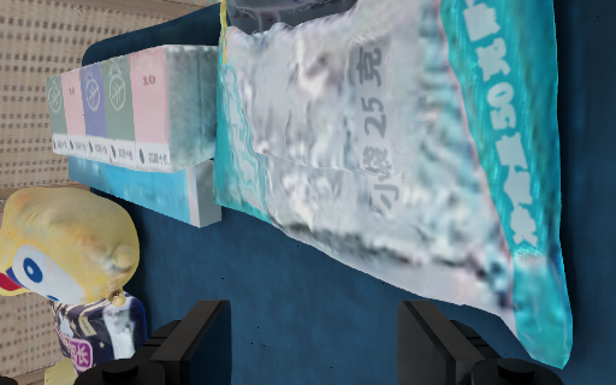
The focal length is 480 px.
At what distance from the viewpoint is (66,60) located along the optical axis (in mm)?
797

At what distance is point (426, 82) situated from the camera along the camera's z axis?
0.169 meters

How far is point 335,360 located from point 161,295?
0.226 m

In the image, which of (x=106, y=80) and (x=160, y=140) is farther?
(x=106, y=80)

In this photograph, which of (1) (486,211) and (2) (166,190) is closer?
(1) (486,211)

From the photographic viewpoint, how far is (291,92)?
0.211 meters

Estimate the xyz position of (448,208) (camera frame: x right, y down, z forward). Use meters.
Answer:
(0.051, 0.006, 0.175)

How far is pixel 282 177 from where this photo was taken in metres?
0.240

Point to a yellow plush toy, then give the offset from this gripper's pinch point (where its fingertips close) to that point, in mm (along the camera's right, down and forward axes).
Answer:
(83,265), offset (-194, 27, 300)

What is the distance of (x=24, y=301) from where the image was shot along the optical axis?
109.3 centimetres

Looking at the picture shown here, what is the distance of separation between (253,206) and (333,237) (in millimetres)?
79

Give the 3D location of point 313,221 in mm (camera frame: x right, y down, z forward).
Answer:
(3, 14, 225)

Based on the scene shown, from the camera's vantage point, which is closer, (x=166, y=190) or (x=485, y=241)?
(x=485, y=241)

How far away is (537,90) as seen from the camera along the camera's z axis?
15.7 cm

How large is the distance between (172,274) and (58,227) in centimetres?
10.4

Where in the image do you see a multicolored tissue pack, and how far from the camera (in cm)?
[106,118], 37.1 cm

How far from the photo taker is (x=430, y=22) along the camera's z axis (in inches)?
6.54

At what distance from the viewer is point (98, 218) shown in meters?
0.430

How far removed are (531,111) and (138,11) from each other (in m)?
0.768
